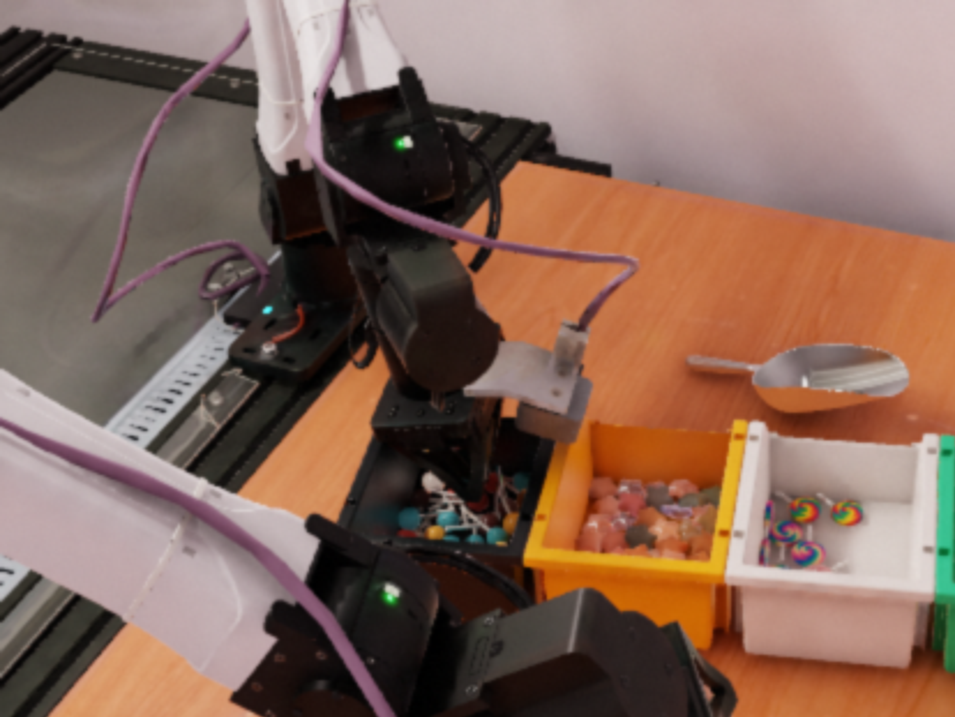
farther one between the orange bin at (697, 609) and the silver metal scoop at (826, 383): silver metal scoop
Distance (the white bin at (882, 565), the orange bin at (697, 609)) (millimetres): 141
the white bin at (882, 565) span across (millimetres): 121
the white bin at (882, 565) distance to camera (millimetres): 1126
